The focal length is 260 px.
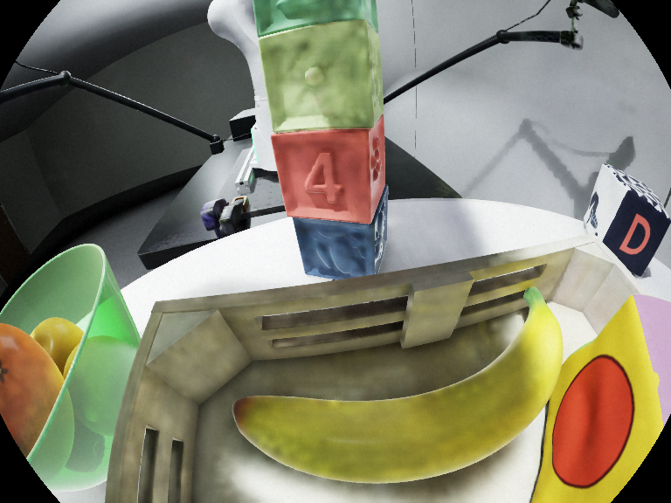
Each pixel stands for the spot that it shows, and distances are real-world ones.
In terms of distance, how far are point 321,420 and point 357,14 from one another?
0.165 metres

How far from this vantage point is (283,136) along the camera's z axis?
123 mm

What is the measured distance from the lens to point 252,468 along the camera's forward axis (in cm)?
8.7

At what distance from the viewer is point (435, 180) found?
1.564 feet

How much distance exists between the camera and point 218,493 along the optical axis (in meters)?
0.074

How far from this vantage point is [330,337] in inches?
5.17

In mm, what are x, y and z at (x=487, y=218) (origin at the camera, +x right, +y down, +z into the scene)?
(156, -34, 231)

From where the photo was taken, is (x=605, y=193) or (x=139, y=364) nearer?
(x=139, y=364)

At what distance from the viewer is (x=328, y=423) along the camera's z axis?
0.255 ft

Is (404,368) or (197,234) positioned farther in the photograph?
(197,234)

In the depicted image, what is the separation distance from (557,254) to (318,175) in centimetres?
14.8

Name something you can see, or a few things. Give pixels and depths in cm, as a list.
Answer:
- red cube (350,179): 13.1 cm
- light green cube (335,56): 9.3 cm
- banana (318,445): 7.1 cm

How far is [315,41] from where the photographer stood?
0.090 m

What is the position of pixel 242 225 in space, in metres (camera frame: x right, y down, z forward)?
(-0.152, -0.042, 0.400)

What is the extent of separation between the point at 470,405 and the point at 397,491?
0.176 feet

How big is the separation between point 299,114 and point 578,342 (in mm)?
222

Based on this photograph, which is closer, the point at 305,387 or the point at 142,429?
the point at 142,429

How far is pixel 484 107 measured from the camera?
857 millimetres
